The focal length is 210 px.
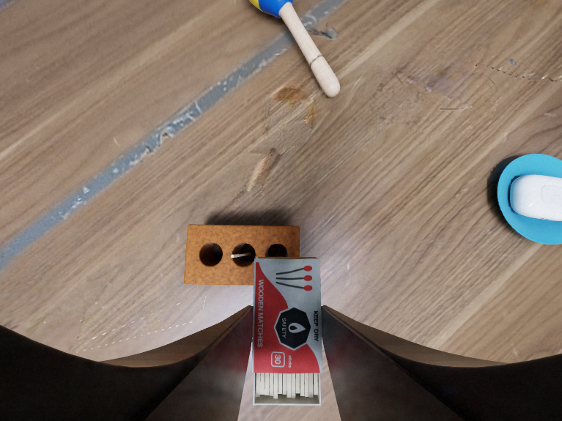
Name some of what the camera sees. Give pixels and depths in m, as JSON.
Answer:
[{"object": "brown block", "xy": [239, 273], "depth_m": 0.180}]

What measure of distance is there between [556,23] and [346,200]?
1.154 ft

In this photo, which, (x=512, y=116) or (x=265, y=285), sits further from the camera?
(x=512, y=116)

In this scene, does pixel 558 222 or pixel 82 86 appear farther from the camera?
pixel 82 86

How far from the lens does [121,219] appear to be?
22.6 centimetres

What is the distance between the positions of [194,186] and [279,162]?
0.10 metres

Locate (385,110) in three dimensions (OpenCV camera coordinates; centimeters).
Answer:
(12.2, -11.7, 24.3)

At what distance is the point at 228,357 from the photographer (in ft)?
0.21

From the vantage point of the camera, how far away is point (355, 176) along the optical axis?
232mm

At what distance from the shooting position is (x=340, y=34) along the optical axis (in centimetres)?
25.5

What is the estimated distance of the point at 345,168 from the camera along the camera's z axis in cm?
23.4

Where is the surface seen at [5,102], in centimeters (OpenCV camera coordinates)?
(-32.0, -12.6, 24.3)

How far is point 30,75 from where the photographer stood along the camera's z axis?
24.7 centimetres

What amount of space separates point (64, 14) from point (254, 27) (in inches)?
9.27

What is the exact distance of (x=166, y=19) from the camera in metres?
0.26

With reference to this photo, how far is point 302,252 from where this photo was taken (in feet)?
0.73

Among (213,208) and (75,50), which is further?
(75,50)

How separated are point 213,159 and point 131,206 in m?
0.10
